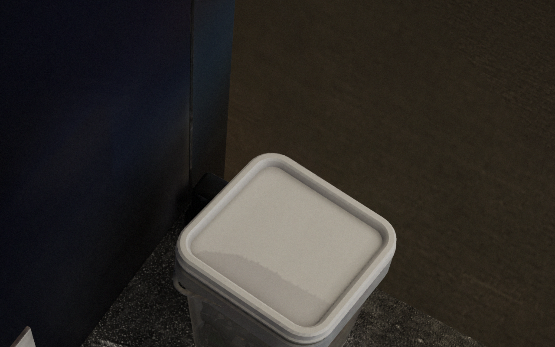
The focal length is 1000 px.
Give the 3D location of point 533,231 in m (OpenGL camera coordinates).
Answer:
(0.636, -0.144, -2.479)

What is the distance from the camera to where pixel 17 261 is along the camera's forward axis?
1.009 m

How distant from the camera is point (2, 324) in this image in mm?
1048

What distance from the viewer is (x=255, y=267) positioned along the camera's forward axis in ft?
3.655

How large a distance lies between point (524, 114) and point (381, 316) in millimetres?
1474

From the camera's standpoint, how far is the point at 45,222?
40.35 inches

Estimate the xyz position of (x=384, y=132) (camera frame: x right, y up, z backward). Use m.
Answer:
(0.281, 0.108, -2.618)

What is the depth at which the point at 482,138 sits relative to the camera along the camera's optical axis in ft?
8.636

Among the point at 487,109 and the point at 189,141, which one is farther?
the point at 487,109

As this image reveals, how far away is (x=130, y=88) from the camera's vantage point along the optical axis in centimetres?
106.1

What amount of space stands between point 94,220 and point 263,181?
20.2cm

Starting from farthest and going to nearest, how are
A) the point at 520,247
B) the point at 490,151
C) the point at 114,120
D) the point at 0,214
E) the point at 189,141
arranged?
the point at 490,151, the point at 520,247, the point at 189,141, the point at 114,120, the point at 0,214

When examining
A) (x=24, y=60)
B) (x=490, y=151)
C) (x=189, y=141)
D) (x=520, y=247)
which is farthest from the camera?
(x=490, y=151)

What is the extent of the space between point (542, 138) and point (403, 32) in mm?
494

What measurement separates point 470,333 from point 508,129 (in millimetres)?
624

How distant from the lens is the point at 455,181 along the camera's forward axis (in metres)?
2.547

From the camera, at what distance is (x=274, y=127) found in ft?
8.527

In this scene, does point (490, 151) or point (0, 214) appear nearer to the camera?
point (0, 214)

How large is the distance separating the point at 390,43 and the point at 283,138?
460mm

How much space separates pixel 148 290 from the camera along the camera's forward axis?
1.353 metres

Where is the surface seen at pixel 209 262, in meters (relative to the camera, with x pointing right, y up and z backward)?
(-0.076, -0.100, -1.114)

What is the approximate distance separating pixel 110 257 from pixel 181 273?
0.530 ft

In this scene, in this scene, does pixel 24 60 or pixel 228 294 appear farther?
pixel 228 294
